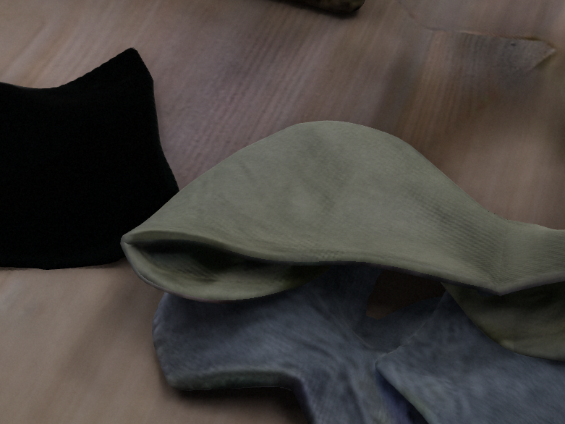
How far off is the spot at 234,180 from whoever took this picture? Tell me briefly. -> Maybe 32.4 cm.
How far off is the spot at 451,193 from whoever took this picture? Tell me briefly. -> Maybe 34.7 cm.
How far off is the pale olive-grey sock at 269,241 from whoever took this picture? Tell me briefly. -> Maybe 30.5 cm.
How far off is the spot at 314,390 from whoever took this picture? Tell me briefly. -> Maybe 28.9 cm.
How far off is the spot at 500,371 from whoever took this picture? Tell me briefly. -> Maybe 30.2 cm.
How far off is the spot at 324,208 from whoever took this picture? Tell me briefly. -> Maybe 32.8 cm.
